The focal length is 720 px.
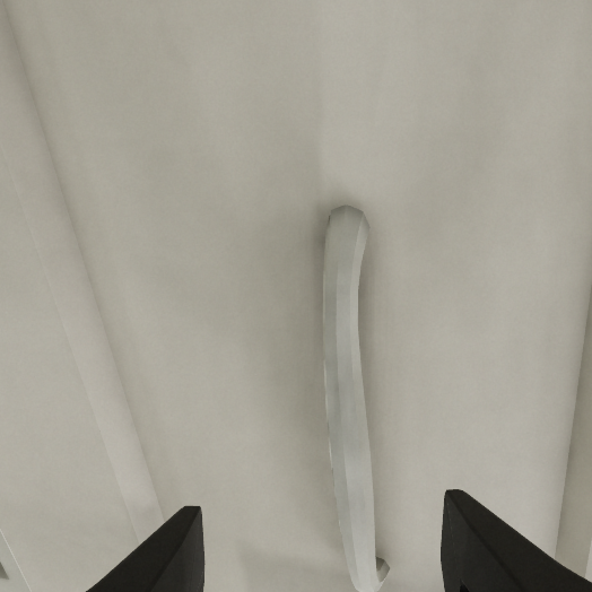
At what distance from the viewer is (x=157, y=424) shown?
0.175 meters

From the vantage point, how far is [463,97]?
10.5cm

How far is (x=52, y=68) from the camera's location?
12.6 centimetres

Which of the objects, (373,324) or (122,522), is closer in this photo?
(373,324)

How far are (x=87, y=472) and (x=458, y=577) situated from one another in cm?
10.9

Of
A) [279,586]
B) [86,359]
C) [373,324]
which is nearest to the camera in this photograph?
[373,324]

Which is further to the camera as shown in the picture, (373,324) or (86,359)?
(86,359)

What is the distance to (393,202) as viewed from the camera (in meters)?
0.118

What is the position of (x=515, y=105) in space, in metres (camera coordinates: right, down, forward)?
(0.033, -0.028, 0.106)

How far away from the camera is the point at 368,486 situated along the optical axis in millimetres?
140

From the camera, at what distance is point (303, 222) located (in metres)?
0.125

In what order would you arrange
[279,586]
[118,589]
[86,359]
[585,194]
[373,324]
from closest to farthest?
[118,589] < [585,194] < [373,324] < [86,359] < [279,586]

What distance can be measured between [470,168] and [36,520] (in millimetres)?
159

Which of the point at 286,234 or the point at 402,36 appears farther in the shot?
the point at 286,234

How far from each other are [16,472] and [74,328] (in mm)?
60

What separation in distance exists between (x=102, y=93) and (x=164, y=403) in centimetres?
7.5

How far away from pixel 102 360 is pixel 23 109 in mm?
60

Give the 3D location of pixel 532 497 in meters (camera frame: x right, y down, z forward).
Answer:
(0.051, 0.043, 0.157)

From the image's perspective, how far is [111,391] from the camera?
17.0 cm

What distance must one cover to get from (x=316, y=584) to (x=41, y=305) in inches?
3.90

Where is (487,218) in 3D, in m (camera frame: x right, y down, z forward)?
(0.031, -0.013, 0.117)

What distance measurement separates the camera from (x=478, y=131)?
0.108 m

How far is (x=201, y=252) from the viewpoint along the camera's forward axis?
13.5cm
